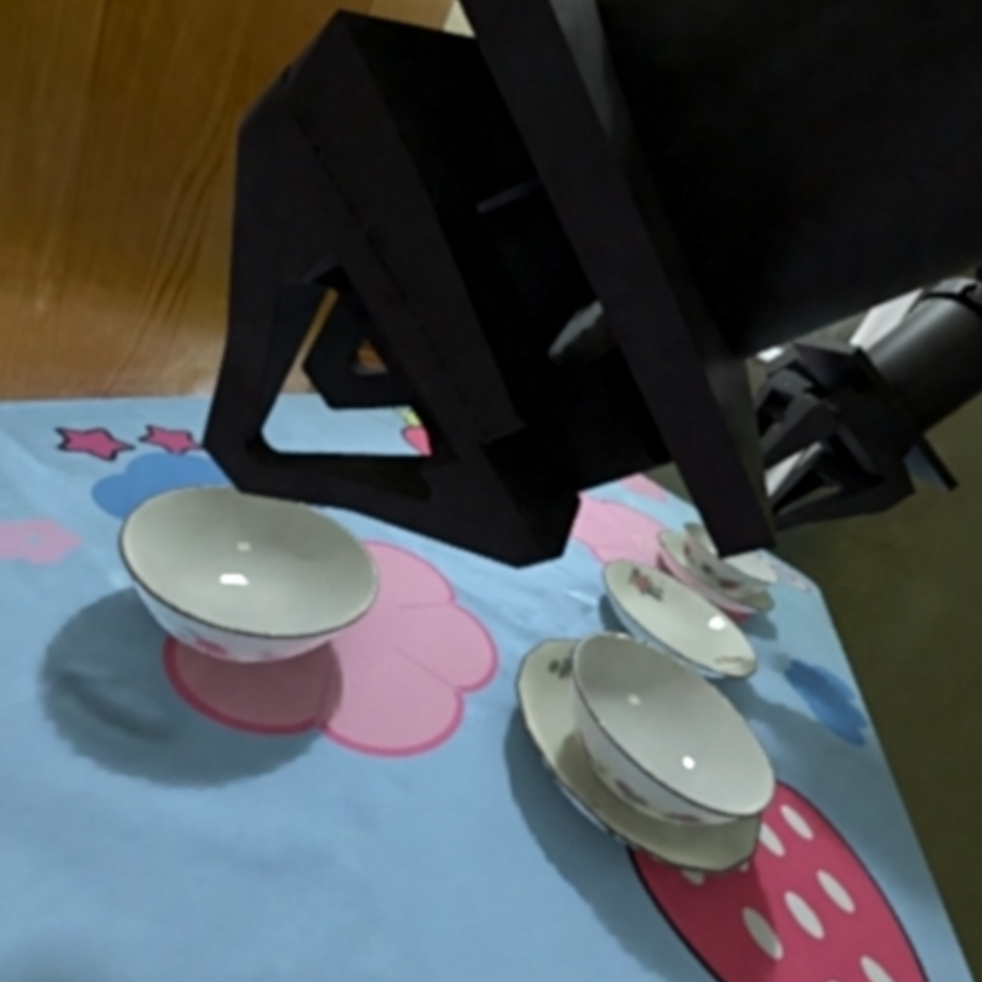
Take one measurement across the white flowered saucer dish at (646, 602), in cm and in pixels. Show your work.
Real size ≈ 11.2 cm
Edge pixels: (603, 578), (756, 666)
Apparent size = √((756 − 603)² + (666 − 578)²) = 177 px
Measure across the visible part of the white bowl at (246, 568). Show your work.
Real size ≈ 8.7 cm
Edge pixels: (129, 573), (377, 573)
Apparent size = 377 − 129 = 248 px
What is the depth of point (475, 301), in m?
0.07
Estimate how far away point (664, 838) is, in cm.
21.2
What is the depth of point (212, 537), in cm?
22.8
